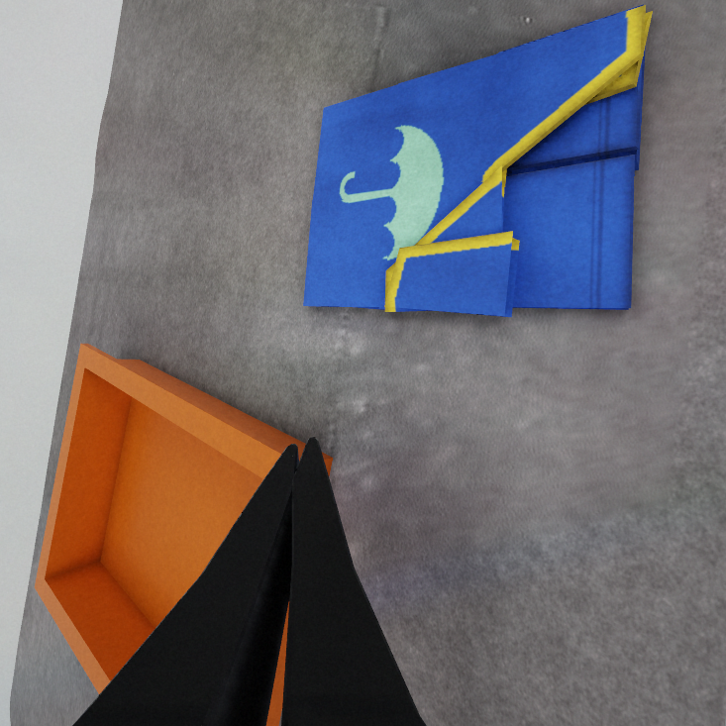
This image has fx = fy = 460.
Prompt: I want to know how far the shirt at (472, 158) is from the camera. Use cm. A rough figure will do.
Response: 27 centimetres

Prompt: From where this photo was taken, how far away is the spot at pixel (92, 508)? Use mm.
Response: 551 millimetres

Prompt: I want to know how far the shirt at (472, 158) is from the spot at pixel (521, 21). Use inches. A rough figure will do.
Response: 4 inches

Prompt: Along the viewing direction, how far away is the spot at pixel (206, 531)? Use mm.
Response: 453 millimetres

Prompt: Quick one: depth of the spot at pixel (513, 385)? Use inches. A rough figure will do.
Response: 11 inches

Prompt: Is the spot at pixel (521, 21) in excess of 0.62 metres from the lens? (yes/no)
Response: No

